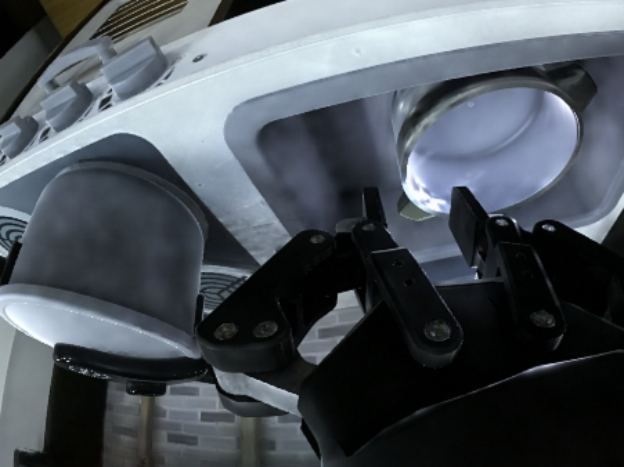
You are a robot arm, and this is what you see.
The camera's distance to the hob knob at (148, 68) comes out to nineteen centimetres.
The depth of the point at (354, 366) is seven centimetres.
Of the point at (341, 354) and the wooden utensil at (147, 442), the camera is closer to the point at (341, 354).
